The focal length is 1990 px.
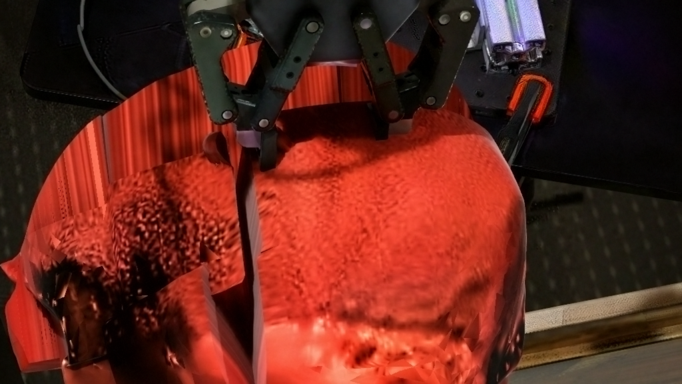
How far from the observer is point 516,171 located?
5.348 ft

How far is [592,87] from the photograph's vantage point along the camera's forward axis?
65.43 inches

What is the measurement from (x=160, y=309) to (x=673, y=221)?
158.4cm

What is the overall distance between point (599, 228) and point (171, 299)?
61.17 inches

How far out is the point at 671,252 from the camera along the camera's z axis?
242.8cm

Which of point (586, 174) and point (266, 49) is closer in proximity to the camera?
point (266, 49)

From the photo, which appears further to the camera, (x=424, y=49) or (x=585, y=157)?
(x=585, y=157)

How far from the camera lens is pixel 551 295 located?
7.859 ft

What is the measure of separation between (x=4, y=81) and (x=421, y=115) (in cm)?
160.9

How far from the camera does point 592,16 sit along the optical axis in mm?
1696

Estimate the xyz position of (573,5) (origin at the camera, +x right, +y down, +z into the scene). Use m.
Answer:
(0.199, -0.160, 1.701)

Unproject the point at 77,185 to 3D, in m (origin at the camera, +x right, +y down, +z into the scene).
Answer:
(-0.138, -0.004, 1.043)

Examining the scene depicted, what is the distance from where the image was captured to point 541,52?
166.0 centimetres

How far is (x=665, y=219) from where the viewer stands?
2451 mm

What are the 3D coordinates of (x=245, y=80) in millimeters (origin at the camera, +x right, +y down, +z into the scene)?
(-51, -60, 1071)

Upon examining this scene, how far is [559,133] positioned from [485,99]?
67 millimetres

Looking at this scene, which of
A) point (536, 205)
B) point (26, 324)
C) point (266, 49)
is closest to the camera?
point (266, 49)

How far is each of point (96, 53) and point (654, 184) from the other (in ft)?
1.559

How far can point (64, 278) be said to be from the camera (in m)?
0.991

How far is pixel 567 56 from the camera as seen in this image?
1.676 metres

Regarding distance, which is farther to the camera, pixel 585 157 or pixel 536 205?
pixel 536 205

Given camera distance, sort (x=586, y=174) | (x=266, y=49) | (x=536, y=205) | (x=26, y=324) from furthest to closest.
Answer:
(x=536, y=205) > (x=586, y=174) > (x=26, y=324) > (x=266, y=49)

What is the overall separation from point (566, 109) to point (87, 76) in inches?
15.71
